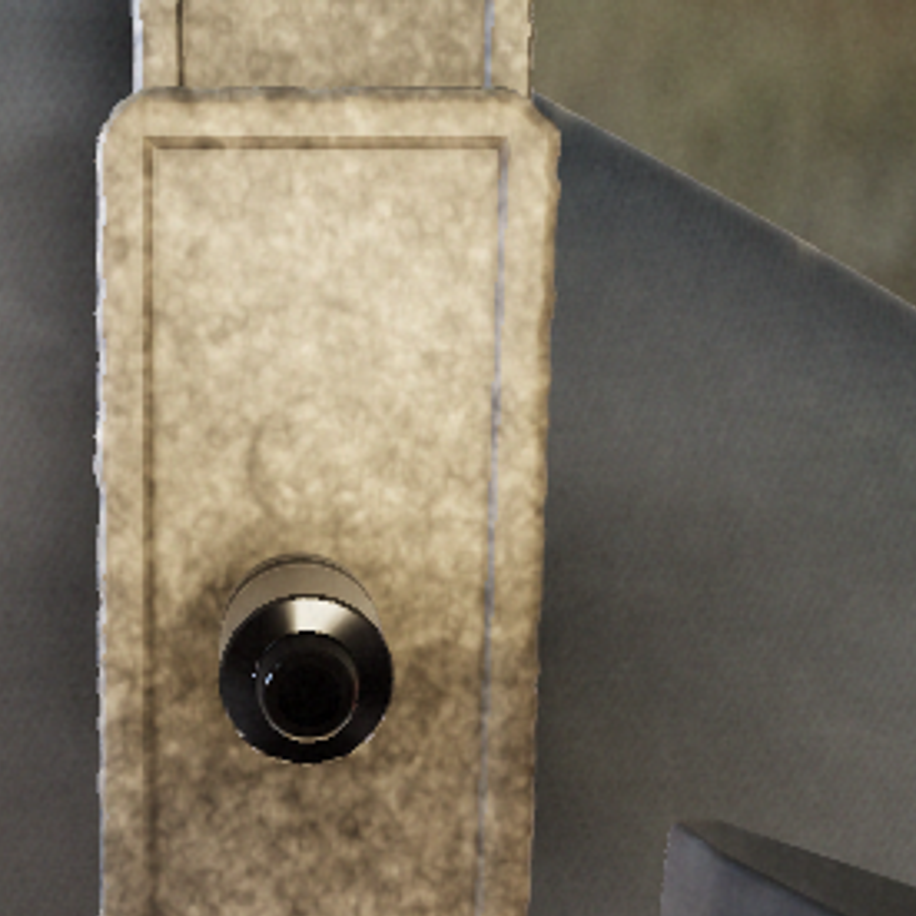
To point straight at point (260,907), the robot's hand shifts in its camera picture down.
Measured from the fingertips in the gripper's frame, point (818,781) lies 8.1 cm to the right, 5.3 cm down and 10.7 cm forward.
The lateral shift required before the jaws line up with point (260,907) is 0.4 cm to the left.
